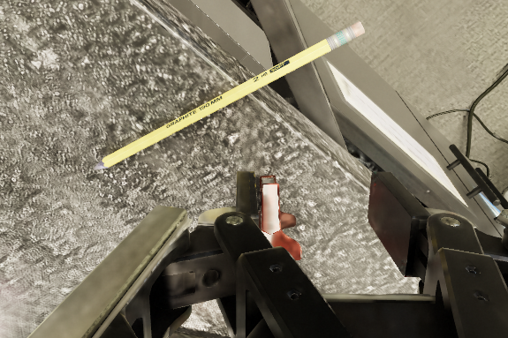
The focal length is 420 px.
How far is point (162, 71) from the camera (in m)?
0.24
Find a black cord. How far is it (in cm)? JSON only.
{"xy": [470, 123], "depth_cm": 121.4}
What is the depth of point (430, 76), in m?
1.17
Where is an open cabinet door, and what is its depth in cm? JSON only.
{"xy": [278, 34], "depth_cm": 27.0}
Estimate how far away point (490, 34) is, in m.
1.10
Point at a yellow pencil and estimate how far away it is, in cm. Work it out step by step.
Pixel: (281, 71)
Edge pixels: (93, 167), (363, 26)
Size in pixels = sqrt((363 - 93)^2 + (167 - 26)^2) = 305 px
True size ≈ 18.3 cm
Depth = focal length * true size / size in pixels = 420 * 18.3 / 305 = 25.2 cm
